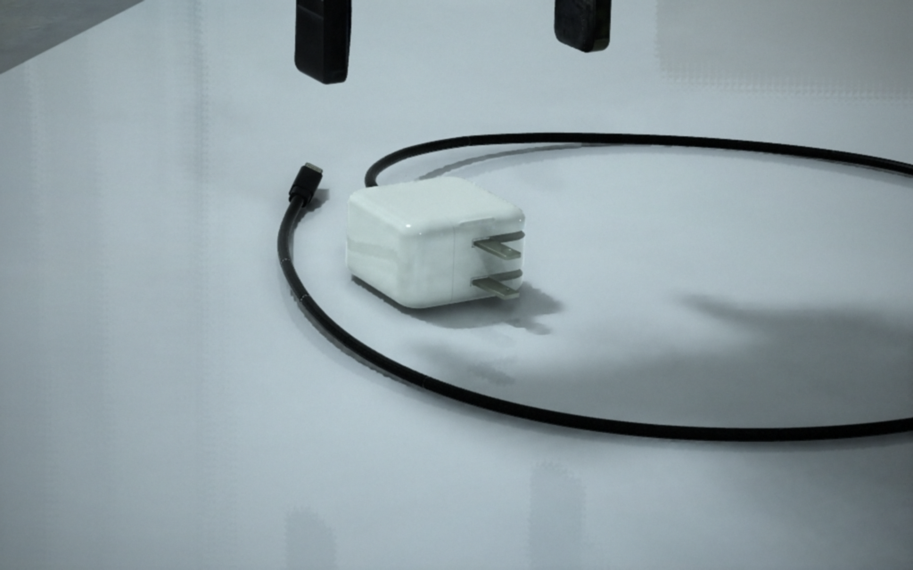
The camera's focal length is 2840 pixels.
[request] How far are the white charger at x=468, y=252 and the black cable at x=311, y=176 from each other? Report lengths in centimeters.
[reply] Roughly 11.7 centimetres.
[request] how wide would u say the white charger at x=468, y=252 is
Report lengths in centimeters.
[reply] Roughly 5.7 centimetres.
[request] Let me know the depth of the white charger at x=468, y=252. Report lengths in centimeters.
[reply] Roughly 87.2 centimetres.
